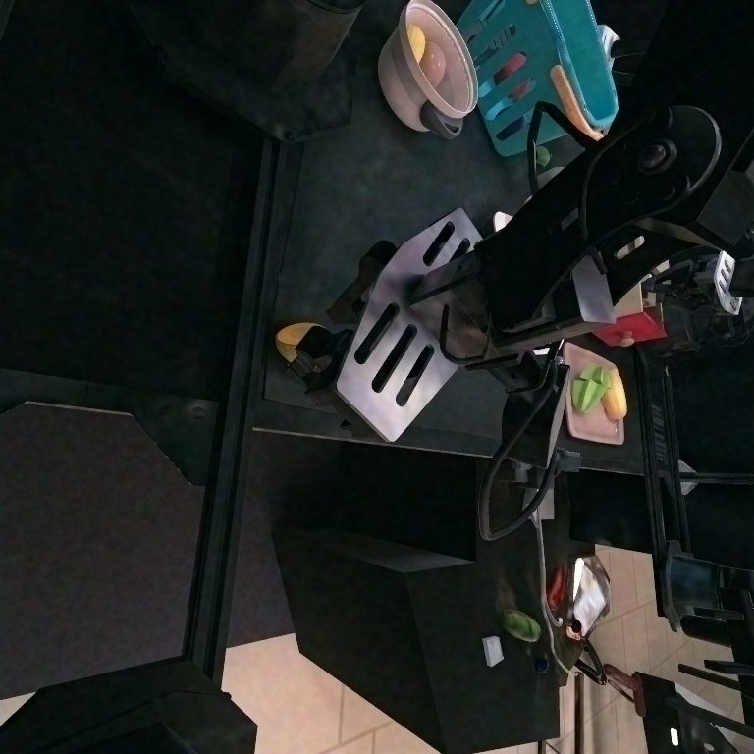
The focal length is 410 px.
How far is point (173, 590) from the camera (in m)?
0.91
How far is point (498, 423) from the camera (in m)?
0.50
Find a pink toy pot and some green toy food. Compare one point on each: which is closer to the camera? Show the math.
Pink toy pot: pixel (412, 88), depth ≈ 41.3 cm
Green toy food: pixel (584, 398), depth ≈ 61.7 cm
Compare the depths: 41.3 < 61.7
Closer: pink toy pot
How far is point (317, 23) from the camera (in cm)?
27.5
